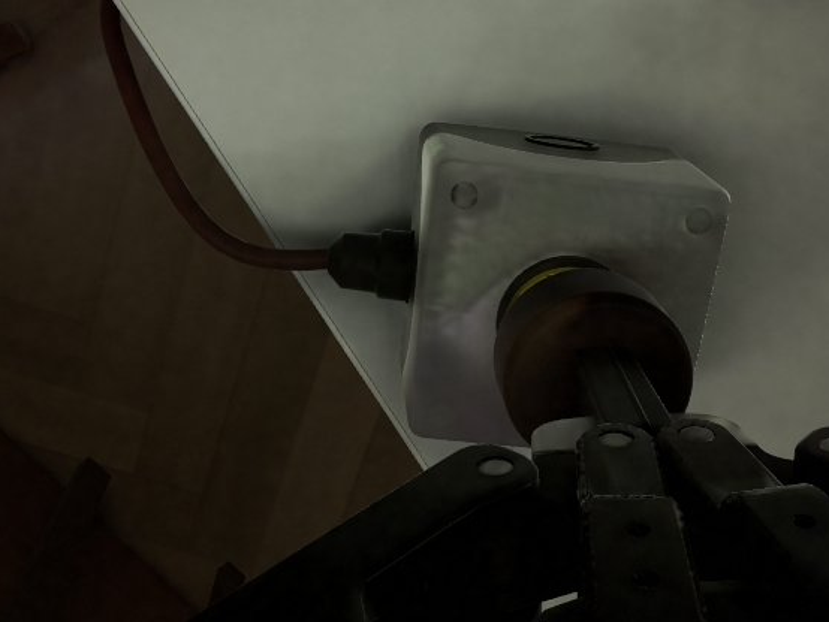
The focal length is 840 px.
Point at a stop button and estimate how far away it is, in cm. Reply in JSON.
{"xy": [497, 248], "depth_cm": 20.3}
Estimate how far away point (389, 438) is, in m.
1.080
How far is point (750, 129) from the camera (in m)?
0.251
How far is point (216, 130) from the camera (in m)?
0.248
